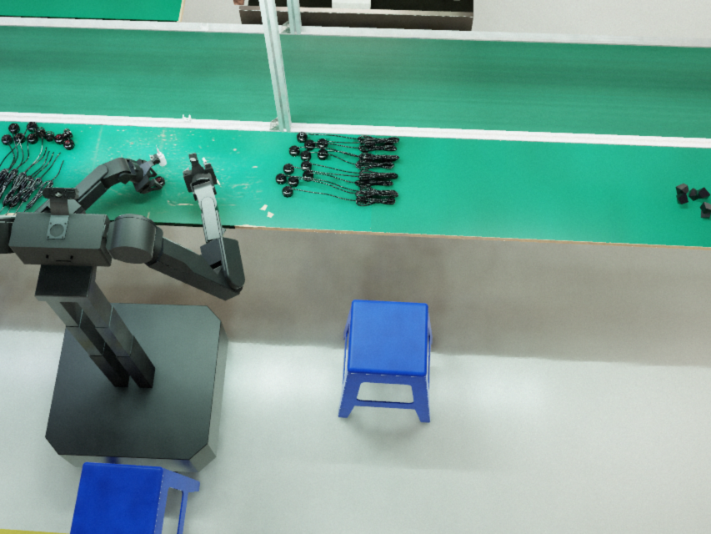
From the camera, the spot at pixel 480,272 is more distant than the spot at pixel 197,284 by 1.09 m.
The spot at pixel 231,107 and the stool located at 132,495 are 1.42 m apart.
Of the spot at pixel 262,303 and the stool located at 132,495, the more remote from the camera is the spot at pixel 262,303.
From the lens, the spot at pixel 212,232 is about 2.79 m away.
In camera coordinates, the spot at pixel 505,130 has a depth of 3.20 m.
The spot at pixel 480,272 and the spot at pixel 197,284 are 1.48 m apart.
From the viewpoint of this photo, the spot at pixel 231,107 is 3.26 m away.
